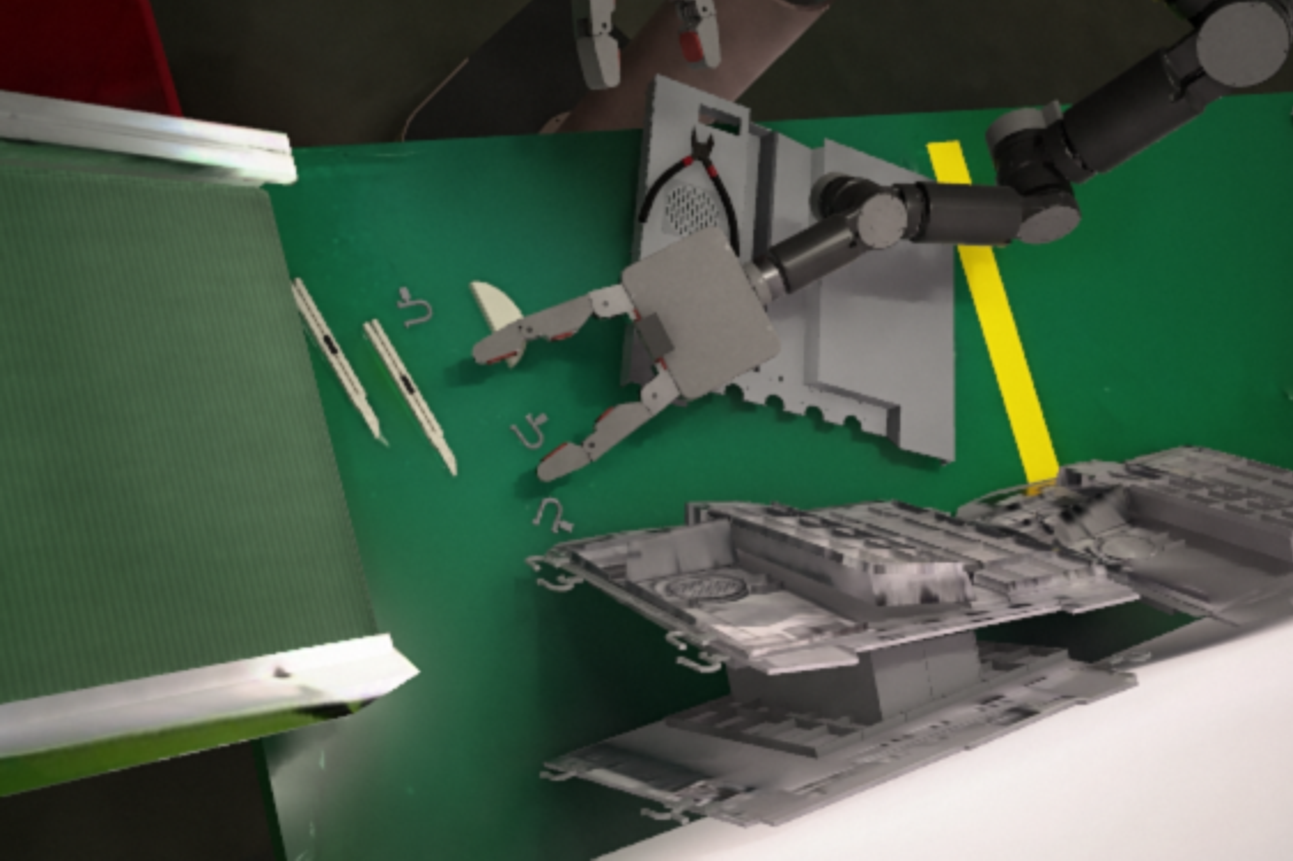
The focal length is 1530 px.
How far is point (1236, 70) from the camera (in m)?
1.561
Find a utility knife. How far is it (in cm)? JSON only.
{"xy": [304, 297], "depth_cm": 144.7}
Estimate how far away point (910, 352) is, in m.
1.753
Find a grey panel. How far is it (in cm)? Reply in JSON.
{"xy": [788, 770], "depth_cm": 124.5}
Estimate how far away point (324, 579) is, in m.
1.274
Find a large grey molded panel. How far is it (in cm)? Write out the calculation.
Pixel: (752, 572)
Edge pixels: (599, 581), (1108, 574)
Apparent span = √((1108 − 599)² + (581 − 574)²) = 509 px
Real span ≈ 46.4 cm
Depth = focal length × real span / apparent span = 1530 × 46.4 / 509 = 139.5 cm
